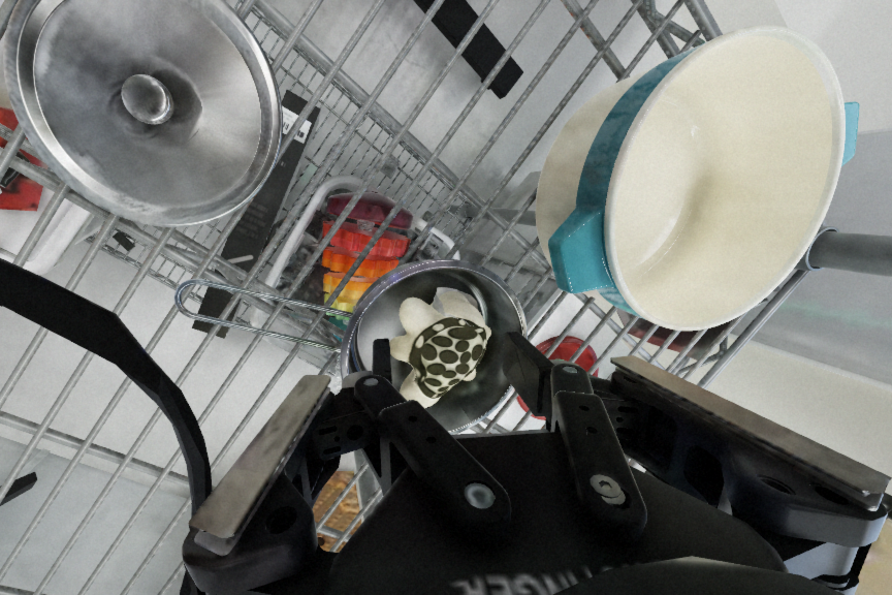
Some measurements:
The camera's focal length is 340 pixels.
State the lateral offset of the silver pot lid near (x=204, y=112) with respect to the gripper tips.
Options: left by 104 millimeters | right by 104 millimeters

left by 104 millimeters

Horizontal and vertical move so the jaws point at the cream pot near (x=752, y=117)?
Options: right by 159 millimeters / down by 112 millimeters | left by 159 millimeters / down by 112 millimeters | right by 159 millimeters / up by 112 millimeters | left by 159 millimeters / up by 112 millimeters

right by 159 millimeters / up by 112 millimeters

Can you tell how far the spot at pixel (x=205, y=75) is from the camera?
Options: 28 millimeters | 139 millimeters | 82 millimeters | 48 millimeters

139 millimeters

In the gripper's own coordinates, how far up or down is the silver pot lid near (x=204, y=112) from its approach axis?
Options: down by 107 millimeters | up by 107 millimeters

up by 107 millimeters

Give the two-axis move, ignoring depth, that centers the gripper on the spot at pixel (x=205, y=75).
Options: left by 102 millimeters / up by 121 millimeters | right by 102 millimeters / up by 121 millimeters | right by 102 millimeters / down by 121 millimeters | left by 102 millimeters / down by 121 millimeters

left by 102 millimeters / up by 121 millimeters

